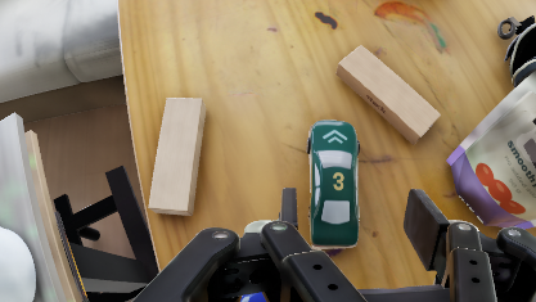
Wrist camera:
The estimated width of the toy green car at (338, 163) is 2.6 cm.
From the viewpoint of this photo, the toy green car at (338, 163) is 19.8 cm away.
